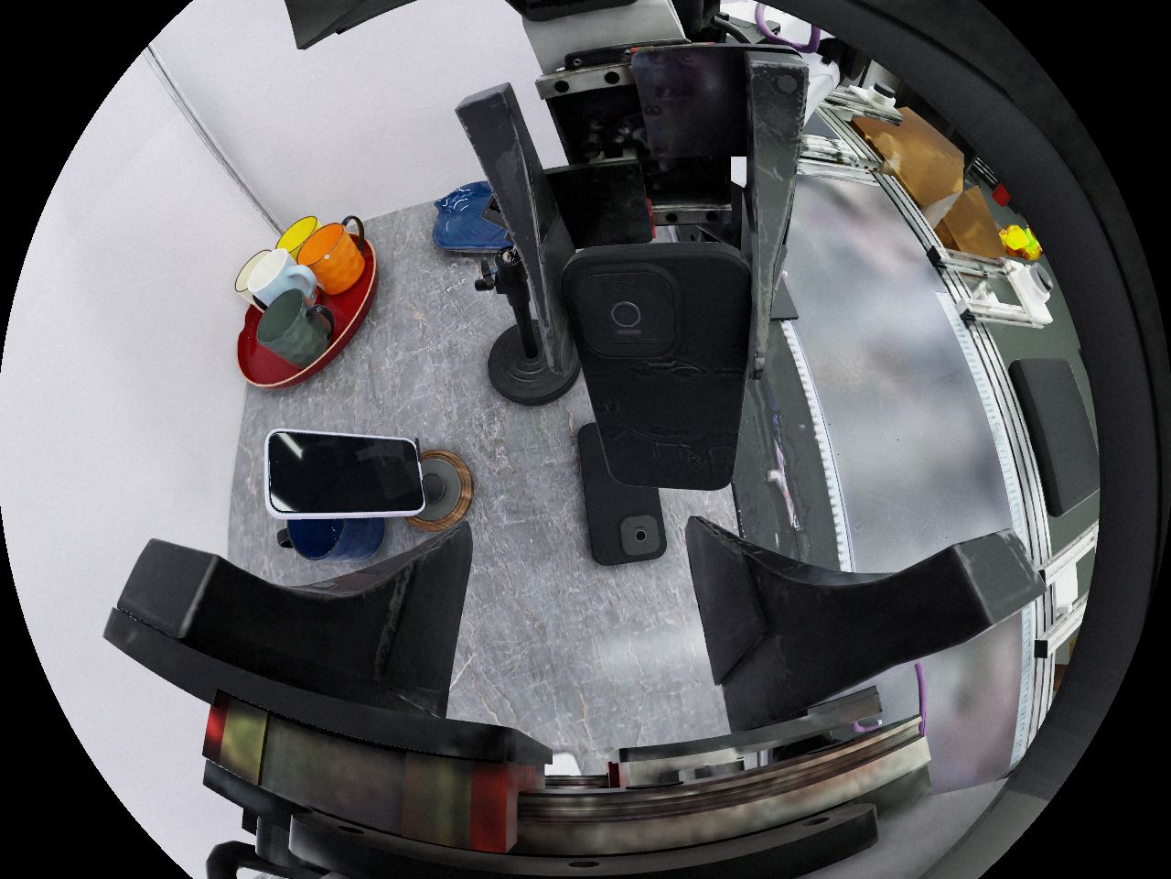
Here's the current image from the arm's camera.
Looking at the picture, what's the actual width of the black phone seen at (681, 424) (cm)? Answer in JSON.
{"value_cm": 7.4}

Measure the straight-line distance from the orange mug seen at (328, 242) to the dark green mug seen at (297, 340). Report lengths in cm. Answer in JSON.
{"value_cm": 20.2}

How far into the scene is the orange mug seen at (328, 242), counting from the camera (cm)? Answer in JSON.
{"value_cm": 51.4}

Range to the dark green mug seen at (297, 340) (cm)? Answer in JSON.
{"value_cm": 44.1}

